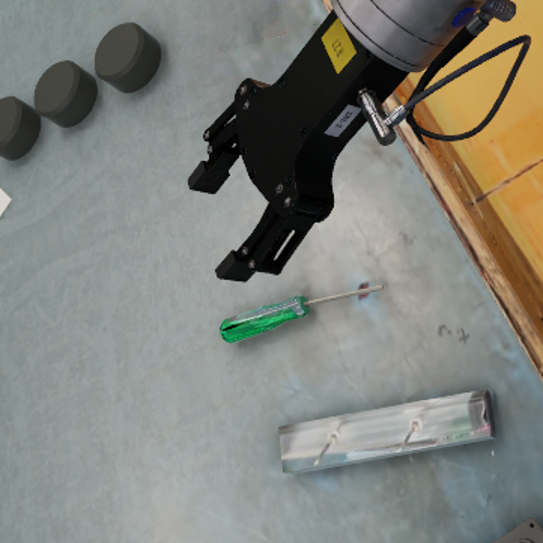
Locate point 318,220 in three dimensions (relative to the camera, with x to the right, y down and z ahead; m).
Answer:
(0.023, -0.026, 0.412)

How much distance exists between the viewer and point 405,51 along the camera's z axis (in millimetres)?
354

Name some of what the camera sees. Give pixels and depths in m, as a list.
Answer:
- dark grey end cap [66,103]: 0.854 m
- flat silvery bar [417,417]: 0.568 m

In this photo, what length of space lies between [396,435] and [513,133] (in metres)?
0.277

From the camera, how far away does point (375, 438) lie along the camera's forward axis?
58.1 cm

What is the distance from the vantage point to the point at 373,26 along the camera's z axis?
0.348 metres

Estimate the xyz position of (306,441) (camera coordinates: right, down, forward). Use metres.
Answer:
(0.025, 0.125, 0.610)

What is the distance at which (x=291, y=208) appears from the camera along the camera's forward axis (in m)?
0.395

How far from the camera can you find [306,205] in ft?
1.314

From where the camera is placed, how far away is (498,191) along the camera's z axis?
26.38 inches

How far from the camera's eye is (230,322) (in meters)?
0.667

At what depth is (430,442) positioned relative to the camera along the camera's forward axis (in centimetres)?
55.8
